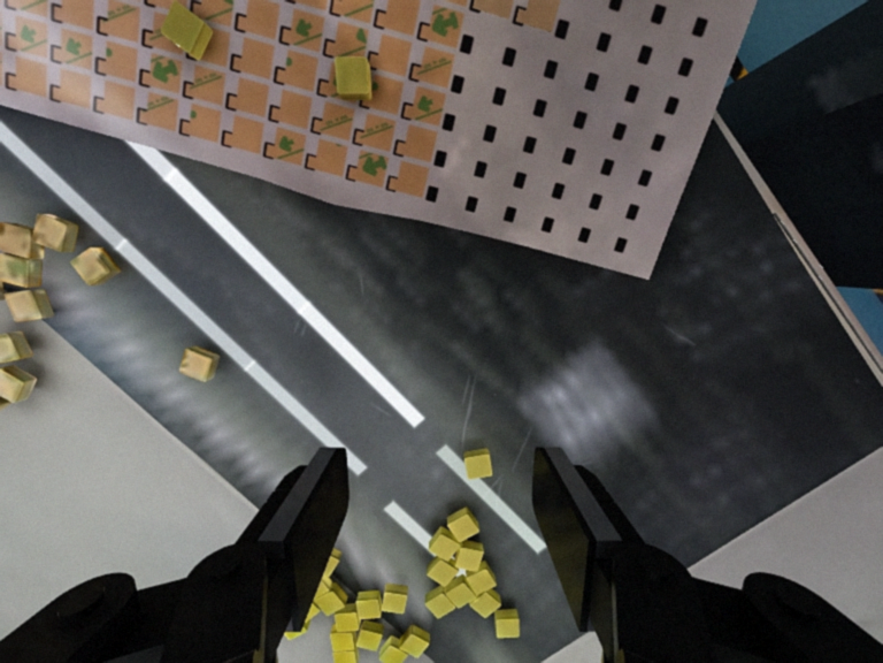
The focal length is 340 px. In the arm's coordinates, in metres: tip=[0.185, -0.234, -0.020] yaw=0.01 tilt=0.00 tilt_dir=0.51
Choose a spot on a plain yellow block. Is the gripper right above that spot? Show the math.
Plain yellow block: pixel (482, 469)
Spot straight below the gripper: (440, 416)
Offset right in the picture ≈ 0.018 m
Offset up in the picture ≈ -0.020 m
Picture right, in the arm's axes = (cos(yaw), sin(yaw)) = (cos(0.01), sin(0.01)) = (1.000, 0.010)
Picture up, in the arm's axes = (-sin(yaw), cos(yaw)) = (-0.010, 1.000)
Move = offset right × picture right + offset up × picture up = 0.018 × (1.000, 0.010) + (-0.020) × (-0.010, 1.000) = (0.018, -0.020) m
New position = tip + move = (0.185, -0.234) + (0.018, -0.020) = (0.203, -0.254) m
Length of the move = √(0.018² + (-0.020)²) = 0.027 m
Lined up (within 0.02 m)? 0.027 ≥ 0.02, so no
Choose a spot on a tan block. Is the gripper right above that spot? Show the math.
Tan block: pixel (39, 306)
Spot straight below the gripper: (440, 416)
Offset right in the picture ≈ -0.150 m
Offset up in the picture ≈ 0.047 m
Picture right, in the arm's axes = (cos(yaw), sin(yaw)) = (cos(0.01), sin(0.01)) = (1.000, 0.010)
Picture up, in the arm's axes = (-sin(yaw), cos(yaw)) = (-0.010, 1.000)
Move = offset right × picture right + offset up × picture up = -0.150 × (1.000, 0.010) + 0.047 × (-0.010, 1.000) = (-0.150, 0.045) m
New position = tip + move = (0.185, -0.234) + (-0.150, 0.045) = (0.035, -0.189) m
Length of the move = √((-0.150)² + 0.045²) = 0.157 m
Lined up (within 0.02 m)? 0.157 ≥ 0.02, so no
